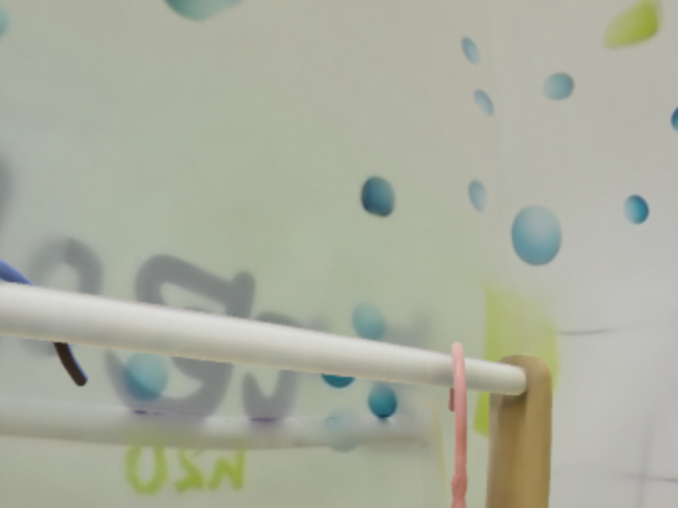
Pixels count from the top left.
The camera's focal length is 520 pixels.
As for the surface at (268,343) and the surface at (22,279), the farther away is the surface at (268,343).
The distance between the lens and the surface at (201,350) is 124 millimeters.
From the surface at (22,279) to the clothes rack at (212,341) it is 50 millimeters.
The distance of the surface at (201,350) from the surface at (545,425) is about 145 millimeters.
The straight-line distance between the surface at (268,343) and the surface at (35,334) is 60 millimeters.
Looking through the camera, the surface at (509,461) is about 197 millimeters away.
